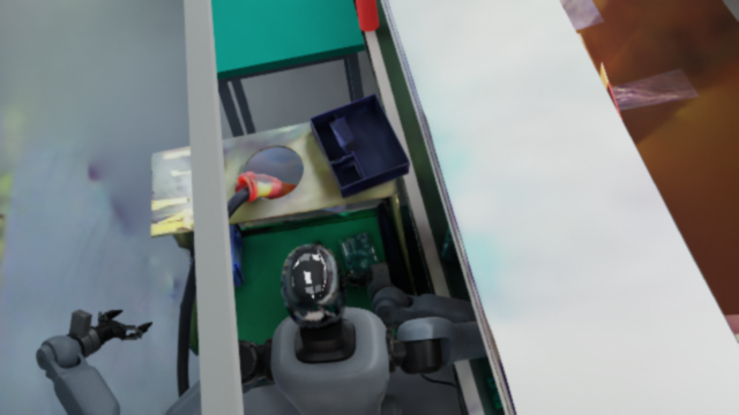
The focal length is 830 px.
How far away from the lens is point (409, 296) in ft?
7.254

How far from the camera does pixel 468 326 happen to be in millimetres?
1993

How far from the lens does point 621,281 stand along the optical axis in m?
1.824

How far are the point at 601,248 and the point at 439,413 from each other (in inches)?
56.68

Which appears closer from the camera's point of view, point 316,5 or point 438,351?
point 438,351

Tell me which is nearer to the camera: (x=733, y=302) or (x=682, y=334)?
(x=682, y=334)

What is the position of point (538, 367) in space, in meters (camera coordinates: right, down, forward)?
(0.345, 0.326, 1.699)

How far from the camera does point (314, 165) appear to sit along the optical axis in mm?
2226

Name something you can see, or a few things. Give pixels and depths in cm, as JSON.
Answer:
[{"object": "black hose", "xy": [186, 310], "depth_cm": 220.4}, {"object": "dark blue plastic tray", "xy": [355, 142], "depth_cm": 218.1}]

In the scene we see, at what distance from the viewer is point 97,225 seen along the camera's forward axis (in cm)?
391.3

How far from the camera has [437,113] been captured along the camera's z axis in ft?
7.183

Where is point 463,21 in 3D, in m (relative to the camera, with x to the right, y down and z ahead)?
(0.274, -0.543, 2.426)

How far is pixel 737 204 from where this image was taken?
2.511 meters

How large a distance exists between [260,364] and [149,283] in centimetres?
188.5

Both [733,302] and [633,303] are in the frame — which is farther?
[733,302]

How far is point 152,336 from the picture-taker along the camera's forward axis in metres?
3.484

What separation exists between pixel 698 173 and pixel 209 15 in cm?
184.1

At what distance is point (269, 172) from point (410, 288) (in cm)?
54.0
